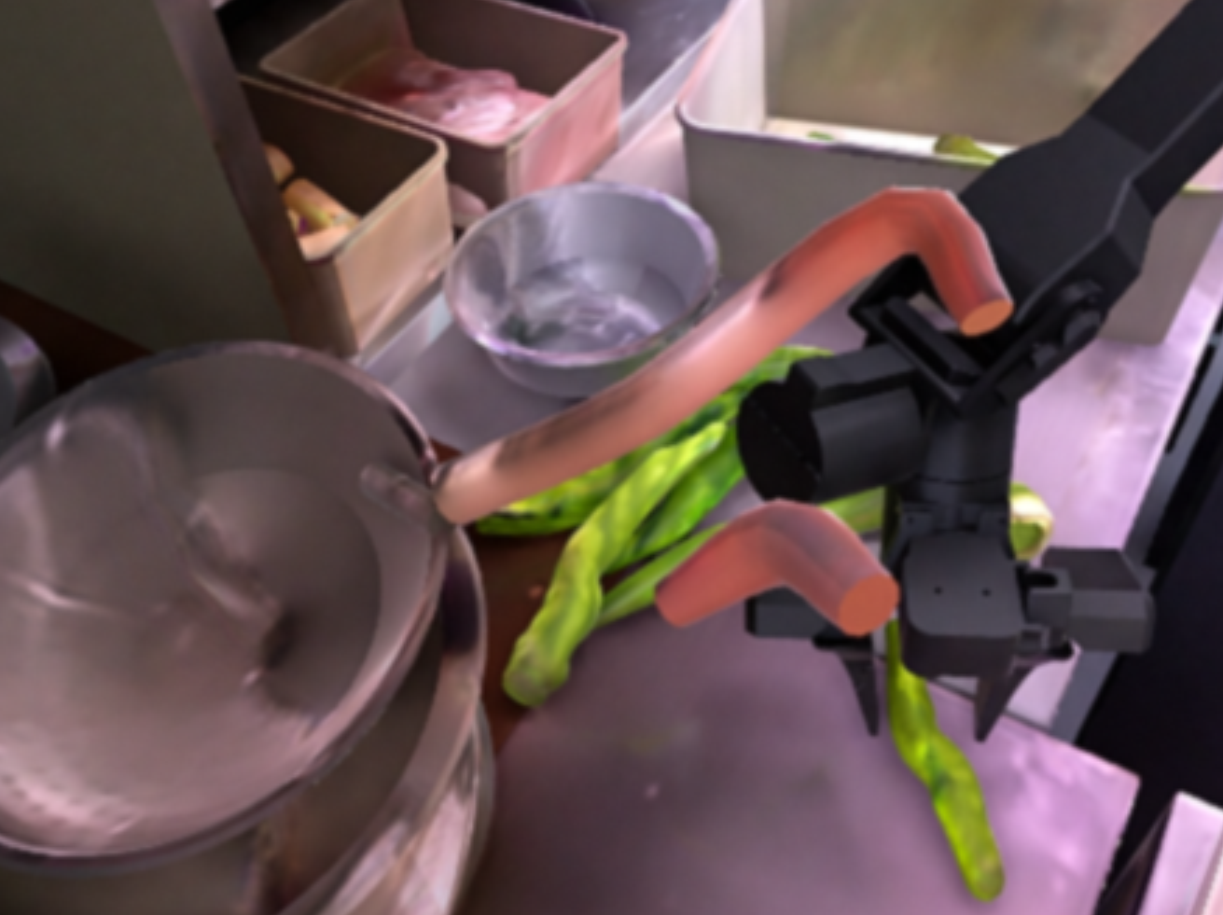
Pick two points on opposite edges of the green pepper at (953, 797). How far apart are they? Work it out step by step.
Actual span ≈ 12.6 cm
Endpoints: (887, 664), (1001, 893)
Apparent span = sqrt((1001 - 887)^2 + (893 - 664)^2) = 256 px
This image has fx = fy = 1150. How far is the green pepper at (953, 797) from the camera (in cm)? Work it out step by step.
Distance from the camera = focal length * actual span / apparent span = 1150 * 12.6 / 256 = 56.6 cm
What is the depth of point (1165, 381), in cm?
76.2
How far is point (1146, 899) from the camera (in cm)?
55.7
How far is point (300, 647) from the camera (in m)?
0.558
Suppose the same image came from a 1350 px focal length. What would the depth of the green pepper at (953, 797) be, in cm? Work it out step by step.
Distance from the camera = focal length * actual span / apparent span = 1350 * 12.6 / 256 = 66.4 cm
